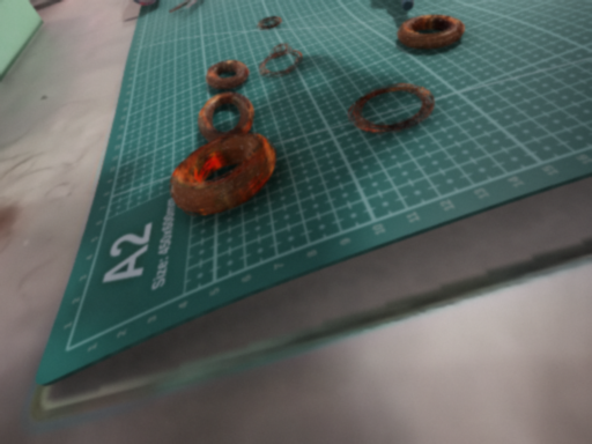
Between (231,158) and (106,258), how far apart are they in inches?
2.50

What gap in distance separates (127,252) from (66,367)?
0.144 ft

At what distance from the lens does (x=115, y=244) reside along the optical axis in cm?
15.0

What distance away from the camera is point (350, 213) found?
0.116 metres

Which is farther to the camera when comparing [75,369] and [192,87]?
[192,87]

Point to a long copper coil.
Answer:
(208, 134)

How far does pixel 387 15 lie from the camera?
226 mm

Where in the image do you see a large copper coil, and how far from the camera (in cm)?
(251, 172), 13.2 cm

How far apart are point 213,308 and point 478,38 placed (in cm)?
16.9

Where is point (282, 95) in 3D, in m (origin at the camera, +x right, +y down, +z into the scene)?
(-0.007, -0.065, 0.189)

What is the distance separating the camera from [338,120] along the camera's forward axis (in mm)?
158

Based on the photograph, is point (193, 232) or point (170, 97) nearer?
point (193, 232)

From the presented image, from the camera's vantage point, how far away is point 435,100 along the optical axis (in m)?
0.147

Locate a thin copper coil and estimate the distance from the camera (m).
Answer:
(386, 126), 0.140 m

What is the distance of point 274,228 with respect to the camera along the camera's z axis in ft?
0.400

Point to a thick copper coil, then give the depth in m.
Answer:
(450,30), 0.171 m

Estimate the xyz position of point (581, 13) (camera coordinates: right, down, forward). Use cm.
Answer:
(12.6, -9.3, 16.2)

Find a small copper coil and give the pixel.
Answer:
(239, 66)

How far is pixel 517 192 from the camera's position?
0.341 feet

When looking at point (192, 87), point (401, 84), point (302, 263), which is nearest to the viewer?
point (302, 263)

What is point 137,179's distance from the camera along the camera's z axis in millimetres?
179

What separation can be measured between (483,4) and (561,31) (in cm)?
5.9
